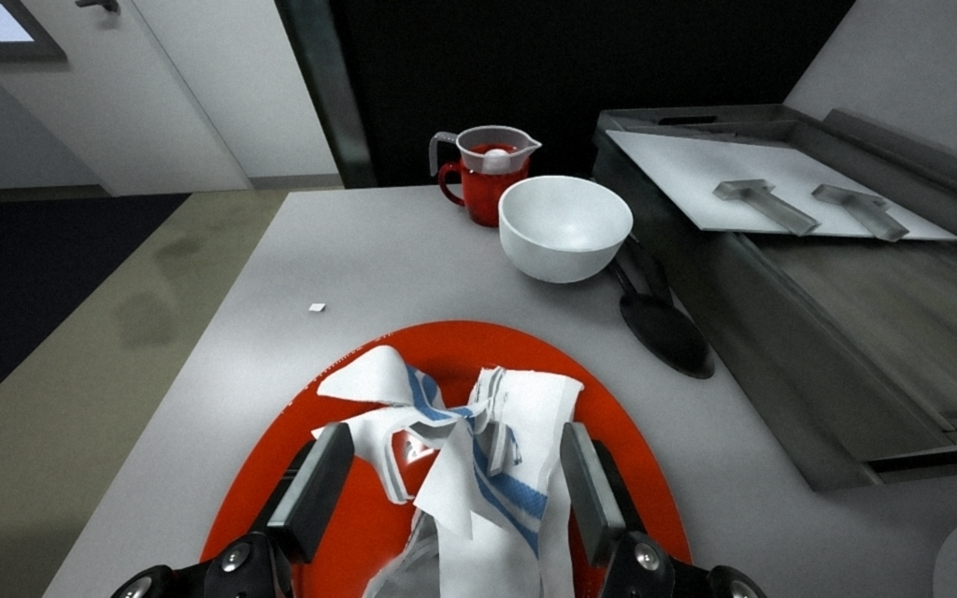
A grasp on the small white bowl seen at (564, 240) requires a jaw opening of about 11.9cm.
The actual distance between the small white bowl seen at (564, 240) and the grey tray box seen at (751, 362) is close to 20.4cm.
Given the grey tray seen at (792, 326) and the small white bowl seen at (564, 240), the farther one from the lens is the small white bowl.
